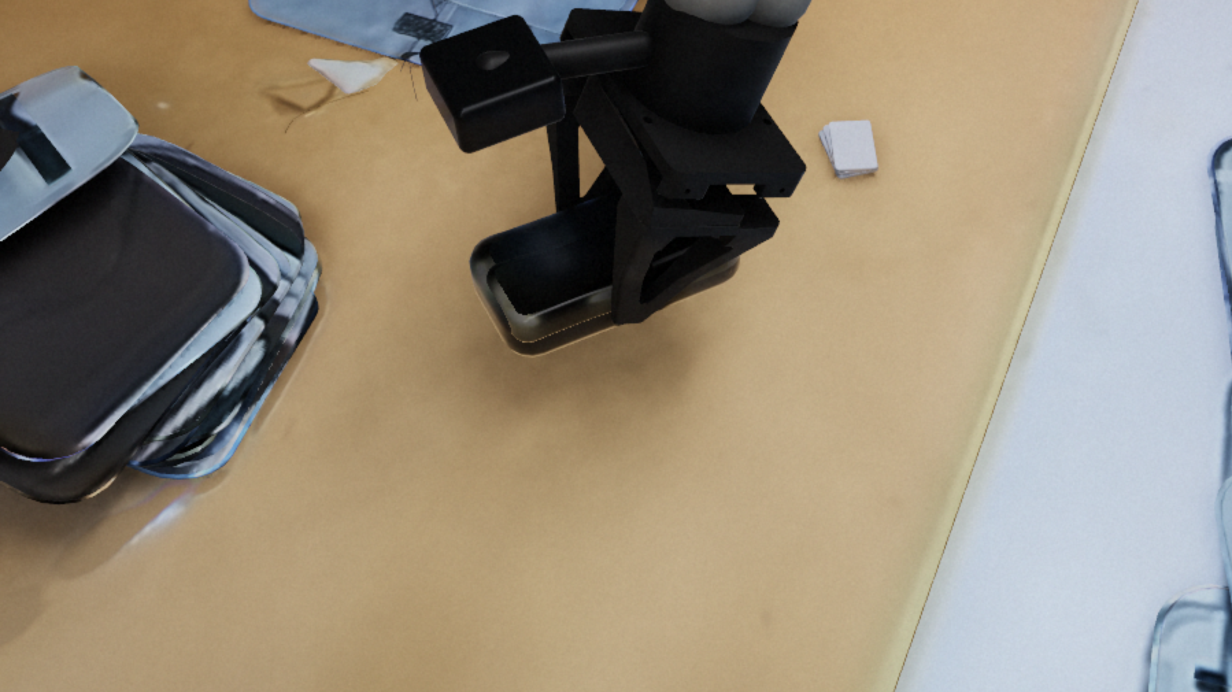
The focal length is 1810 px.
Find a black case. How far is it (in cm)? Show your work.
Location: (514, 276)
Edges: (539, 218), (583, 339)
Apparent size = sqrt((583 - 539)**2 + (339 - 218)**2) = 129 px
Physical size ~ 5.6 cm
Depth = focal length * physical size / apparent size = 1810 * 5.6 / 129 = 78.6 cm
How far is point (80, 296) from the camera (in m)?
0.761
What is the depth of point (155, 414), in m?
0.758
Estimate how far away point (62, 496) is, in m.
0.724
